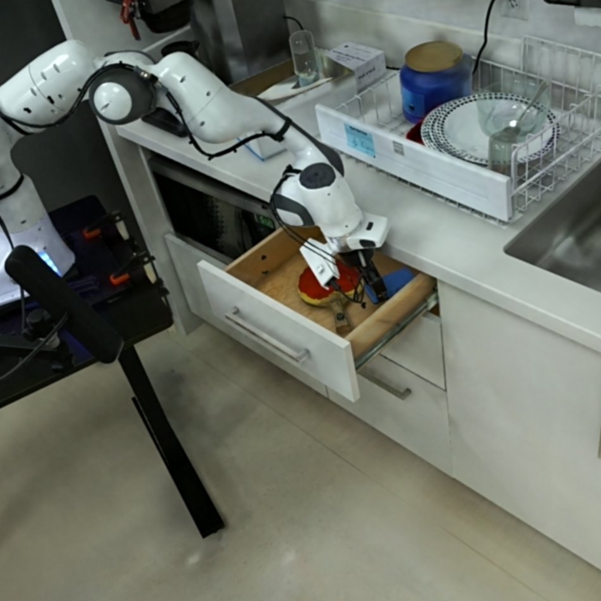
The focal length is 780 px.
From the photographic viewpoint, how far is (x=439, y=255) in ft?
5.135

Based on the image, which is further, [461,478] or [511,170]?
[461,478]

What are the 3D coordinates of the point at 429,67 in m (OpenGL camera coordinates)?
(0.302, 0.546, -1.824)

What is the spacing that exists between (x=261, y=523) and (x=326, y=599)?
300mm

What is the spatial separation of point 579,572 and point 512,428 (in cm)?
47.5

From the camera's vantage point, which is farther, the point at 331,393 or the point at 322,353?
the point at 331,393

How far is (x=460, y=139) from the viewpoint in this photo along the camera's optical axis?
5.569 feet

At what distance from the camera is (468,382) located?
1.760 metres

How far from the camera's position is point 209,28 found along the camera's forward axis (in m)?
2.129

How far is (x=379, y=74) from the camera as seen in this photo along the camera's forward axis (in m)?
2.163

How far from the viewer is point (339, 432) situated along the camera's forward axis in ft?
7.772

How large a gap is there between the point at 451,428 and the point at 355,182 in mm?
654

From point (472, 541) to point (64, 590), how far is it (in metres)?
1.114

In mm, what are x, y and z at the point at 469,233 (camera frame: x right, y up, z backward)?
(346, 138, -1600)

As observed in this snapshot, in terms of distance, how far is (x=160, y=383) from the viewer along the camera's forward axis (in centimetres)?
265.9

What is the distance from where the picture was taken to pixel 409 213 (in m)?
1.687

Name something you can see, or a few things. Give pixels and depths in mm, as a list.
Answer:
- white dish rack (453, 180): 1596 mm
- microwave door (194, 213): 2253 mm

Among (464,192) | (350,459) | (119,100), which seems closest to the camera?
(119,100)
